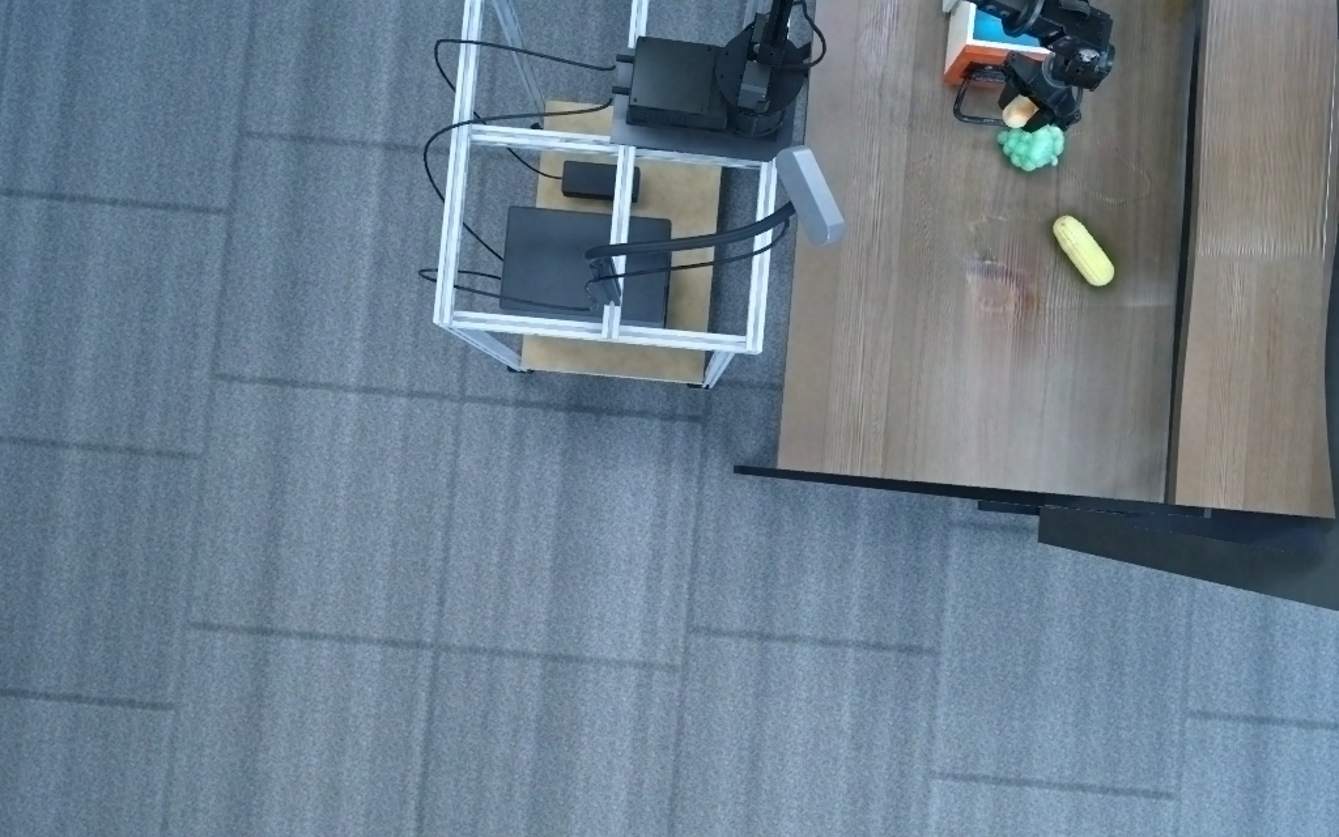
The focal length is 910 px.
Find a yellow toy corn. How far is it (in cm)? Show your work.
Location: (1099, 266)
Edge pixels: (1059, 218), (1107, 282)
Size in the image = sqrt((1107 - 1059)^2 + (282 - 218)^2) = 80 px
Physical size ≈ 9.7 cm
Distance from the camera = focal length * physical size / size in the image = 910 * 9.7 / 80 = 110.3 cm
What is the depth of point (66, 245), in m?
1.856
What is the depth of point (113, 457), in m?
1.838
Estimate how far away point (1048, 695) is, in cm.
182.5
